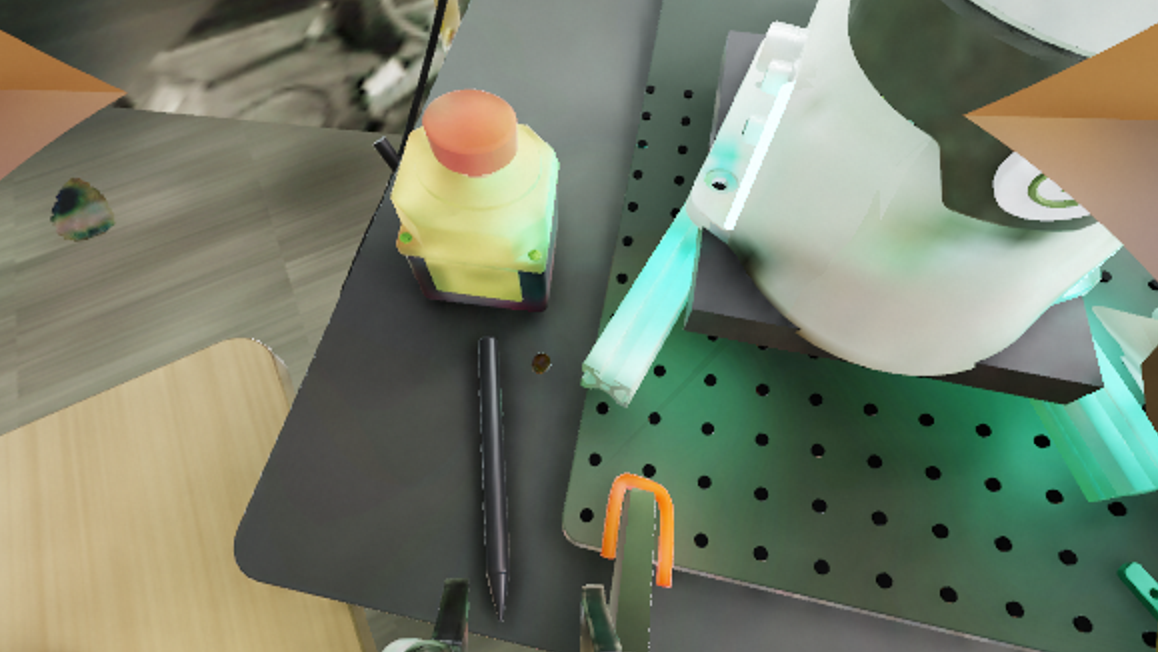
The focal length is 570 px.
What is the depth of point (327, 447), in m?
0.29
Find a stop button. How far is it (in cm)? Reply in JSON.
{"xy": [477, 247], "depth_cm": 27.2}
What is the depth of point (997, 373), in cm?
24.4
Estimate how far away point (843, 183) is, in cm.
20.7
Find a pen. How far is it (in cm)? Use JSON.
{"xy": [489, 365], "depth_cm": 29.7}
